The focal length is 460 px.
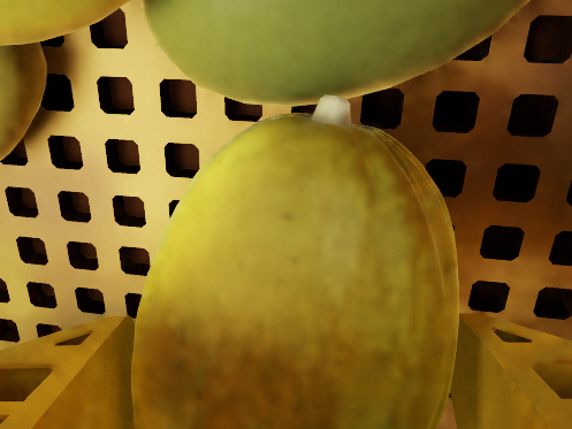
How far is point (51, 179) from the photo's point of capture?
14.9 centimetres

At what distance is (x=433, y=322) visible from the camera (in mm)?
67

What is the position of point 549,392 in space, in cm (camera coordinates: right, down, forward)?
(3.4, 2.3, 6.2)

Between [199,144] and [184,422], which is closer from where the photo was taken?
[184,422]

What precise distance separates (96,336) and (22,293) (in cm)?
11.2

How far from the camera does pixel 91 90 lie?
0.14 metres

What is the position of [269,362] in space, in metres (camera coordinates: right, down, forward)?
(-0.002, 0.020, 0.063)

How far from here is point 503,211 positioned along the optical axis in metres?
0.13

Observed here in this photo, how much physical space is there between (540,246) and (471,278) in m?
0.02

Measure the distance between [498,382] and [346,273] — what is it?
30 mm

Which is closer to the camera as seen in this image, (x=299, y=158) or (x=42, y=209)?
(x=299, y=158)

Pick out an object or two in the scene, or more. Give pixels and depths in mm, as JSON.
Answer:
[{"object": "mango", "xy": [306, 341], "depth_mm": 62}]

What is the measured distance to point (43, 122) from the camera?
141 millimetres

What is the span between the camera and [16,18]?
63 millimetres

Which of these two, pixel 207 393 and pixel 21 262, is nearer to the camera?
pixel 207 393

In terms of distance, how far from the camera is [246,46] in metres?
0.08

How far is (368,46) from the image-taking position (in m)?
0.08
